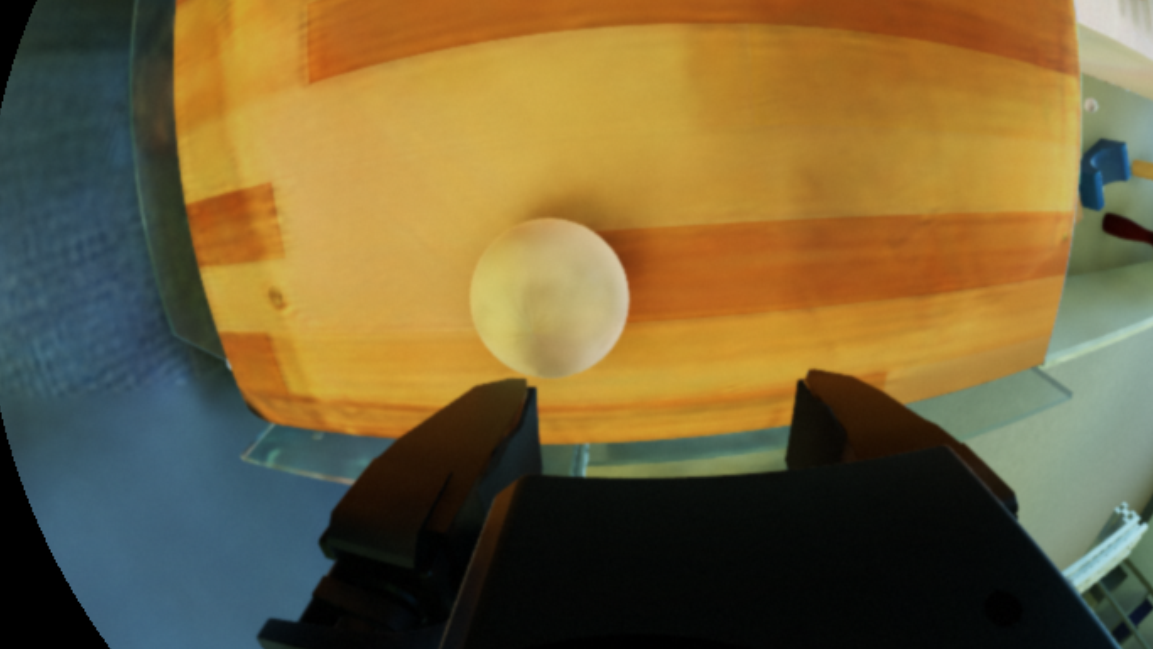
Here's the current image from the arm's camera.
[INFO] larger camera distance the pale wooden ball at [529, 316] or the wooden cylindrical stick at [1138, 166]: wooden cylindrical stick
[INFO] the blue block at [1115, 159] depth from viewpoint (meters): 0.20
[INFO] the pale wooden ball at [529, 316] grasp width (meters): 0.04
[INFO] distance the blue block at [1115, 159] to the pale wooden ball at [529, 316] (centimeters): 41
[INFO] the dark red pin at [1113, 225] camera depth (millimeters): 217
